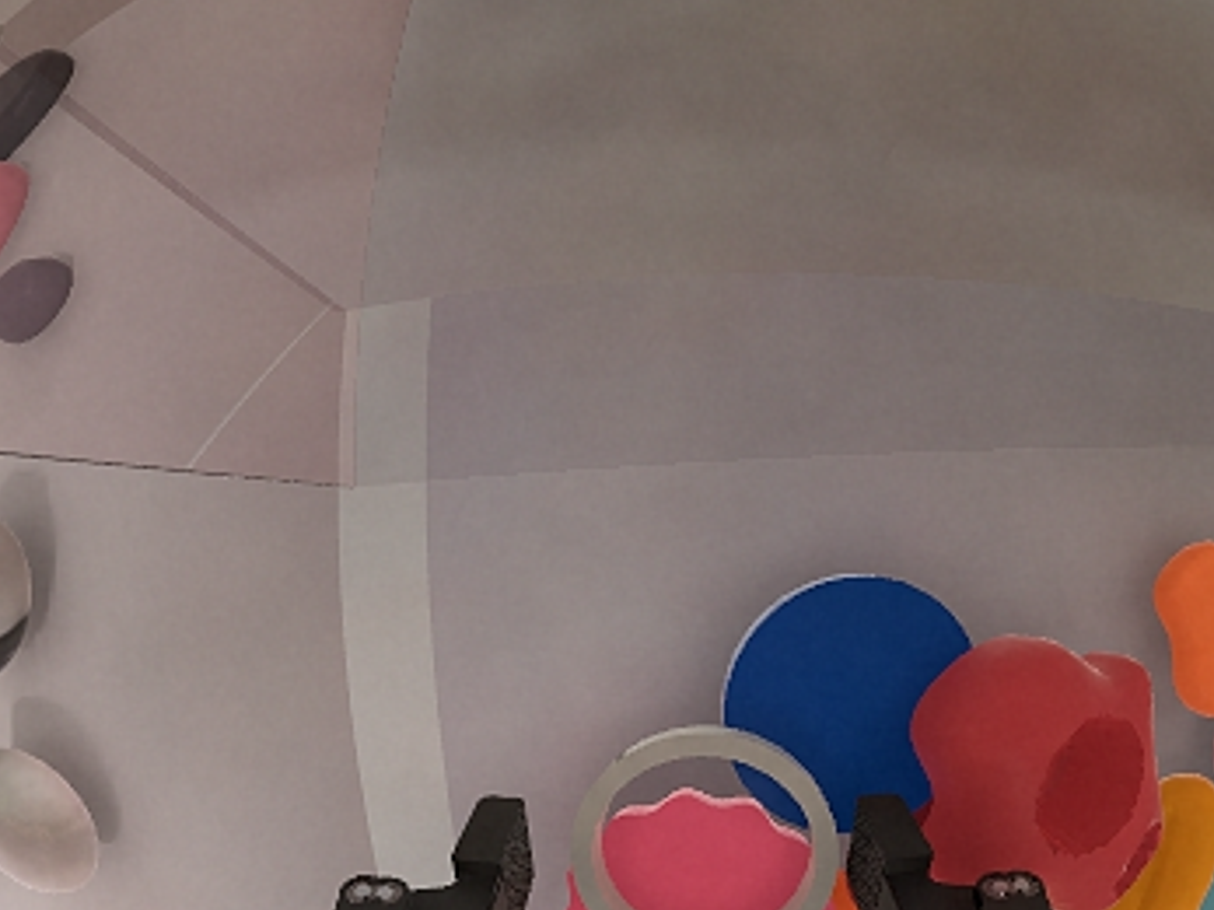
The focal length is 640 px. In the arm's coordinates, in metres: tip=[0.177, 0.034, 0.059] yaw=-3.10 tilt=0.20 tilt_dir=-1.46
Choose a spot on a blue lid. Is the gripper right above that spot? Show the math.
Blue lid: at (809, 680)
Where the gripper would land: (691, 820)
Offset right in the picture: about 0.021 m
Offset up in the picture: about 0.027 m
Picture right, in the arm's axes = (cos(yaw), sin(yaw)) = (cos(-3.10), sin(-3.10)) = (-0.999, -0.042)
Picture up, in the arm's axes = (-sin(yaw), cos(yaw)) = (0.042, -0.999)
Move = offset right * picture right + offset up * picture up = 0.021 * (-0.999, -0.042) + 0.027 * (0.042, -0.999) = (-0.020, -0.028) m
Target = tip + move = (0.177, 0.034) + (-0.020, -0.028) = (0.157, 0.006) m
Length of the move = sqrt((-0.020)^2 + (-0.028)^2) = 0.034 m
Lined up (within 0.02 m)? 0.034 >= 0.02, so no
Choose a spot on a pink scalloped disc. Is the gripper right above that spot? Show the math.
Pink scalloped disc: at (732, 859)
Where the gripper would land: (691, 820)
Offset right in the picture: about 0.009 m
Offset up in the picture: about -0.007 m
Picture right, in the arm's axes = (cos(yaw), sin(yaw)) = (cos(-3.10), sin(-3.10)) = (-0.999, -0.042)
Picture up, in the arm's axes = (-sin(yaw), cos(yaw)) = (0.042, -0.999)
Move = offset right * picture right + offset up * picture up = 0.009 * (-0.999, -0.042) + (-0.007) * (0.042, -0.999) = (-0.009, 0.007) m
Target = tip + move = (0.177, 0.034) + (-0.009, 0.007) = (0.168, 0.041) m
Length of the move = sqrt((-0.009)^2 + 0.007^2) = 0.011 m
Lined up (within 0.02 m)? 0.011 < 0.02, so yes
